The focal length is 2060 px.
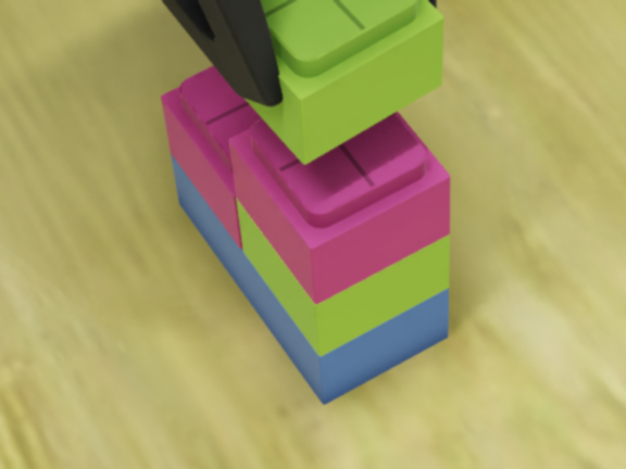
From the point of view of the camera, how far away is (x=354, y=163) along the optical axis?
395 mm

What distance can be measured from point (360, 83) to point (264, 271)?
0.238 ft

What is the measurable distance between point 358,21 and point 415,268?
0.07 m

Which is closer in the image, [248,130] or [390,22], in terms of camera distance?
[390,22]

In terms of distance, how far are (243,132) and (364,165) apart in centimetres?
2.7

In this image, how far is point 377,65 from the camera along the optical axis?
1.207ft

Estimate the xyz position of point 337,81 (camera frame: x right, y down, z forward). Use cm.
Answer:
(0.4, -2.7, 36.4)

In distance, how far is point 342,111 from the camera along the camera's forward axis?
14.63 inches

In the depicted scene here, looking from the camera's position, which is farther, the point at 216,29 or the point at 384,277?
the point at 384,277

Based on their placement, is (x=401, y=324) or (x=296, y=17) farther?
(x=401, y=324)

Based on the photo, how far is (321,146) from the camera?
375mm

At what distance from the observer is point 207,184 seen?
1.436 ft

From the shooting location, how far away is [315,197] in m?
0.39

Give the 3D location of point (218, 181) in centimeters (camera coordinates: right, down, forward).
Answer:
(-1.9, -1.1, 42.8)

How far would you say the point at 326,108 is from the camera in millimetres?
368

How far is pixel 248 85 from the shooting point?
0.37 m

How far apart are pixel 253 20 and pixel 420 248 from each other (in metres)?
0.08

